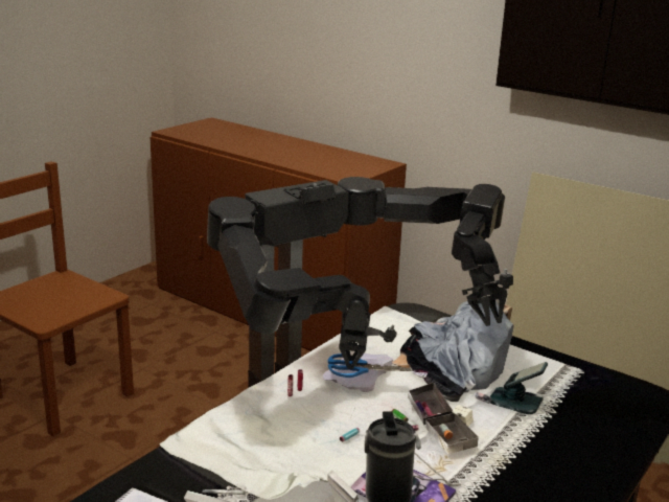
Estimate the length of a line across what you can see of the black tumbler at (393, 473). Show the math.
Real size ≈ 9.0 cm
Endpoints: (366, 472), (412, 474)
Size in the image = √((412 − 366)² + (474 − 472)²) = 46 px
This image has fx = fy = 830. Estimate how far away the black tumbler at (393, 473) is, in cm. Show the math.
Depth = focal length × real size ÷ size in the image = 830 × 9.0 ÷ 46 = 162.4 cm
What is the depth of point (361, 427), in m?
1.995
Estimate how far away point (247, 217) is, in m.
2.071
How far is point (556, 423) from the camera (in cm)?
205.0
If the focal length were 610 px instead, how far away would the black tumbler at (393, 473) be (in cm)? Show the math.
Depth = focal length × real size ÷ size in the image = 610 × 9.0 ÷ 46 = 119.3 cm
